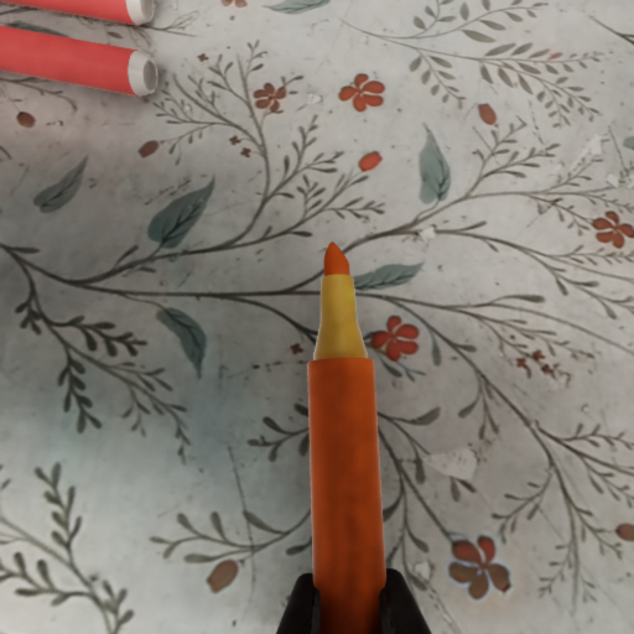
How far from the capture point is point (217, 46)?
0.539 ft

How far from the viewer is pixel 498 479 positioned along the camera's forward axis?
13.2cm

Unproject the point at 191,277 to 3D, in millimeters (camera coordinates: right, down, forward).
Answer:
(-44, -14, 145)

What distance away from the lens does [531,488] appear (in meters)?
0.131

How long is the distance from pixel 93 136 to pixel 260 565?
0.533 feet

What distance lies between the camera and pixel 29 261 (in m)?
0.147

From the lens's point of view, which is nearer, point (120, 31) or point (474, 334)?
point (474, 334)

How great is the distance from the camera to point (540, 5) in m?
0.168

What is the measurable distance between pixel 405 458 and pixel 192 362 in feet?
0.253

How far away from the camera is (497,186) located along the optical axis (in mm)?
152

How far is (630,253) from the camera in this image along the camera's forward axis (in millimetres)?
146

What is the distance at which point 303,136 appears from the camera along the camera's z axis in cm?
15.6

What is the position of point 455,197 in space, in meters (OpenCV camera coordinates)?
(0.051, -0.044, 0.151)

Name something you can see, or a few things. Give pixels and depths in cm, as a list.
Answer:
- red pen (51,48): 14.6 cm
- orange pen (351,462): 8.1 cm

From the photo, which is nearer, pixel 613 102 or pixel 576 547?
pixel 576 547

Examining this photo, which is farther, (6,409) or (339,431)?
(6,409)

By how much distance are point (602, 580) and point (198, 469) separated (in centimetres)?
12.9

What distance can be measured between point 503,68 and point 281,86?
87 millimetres
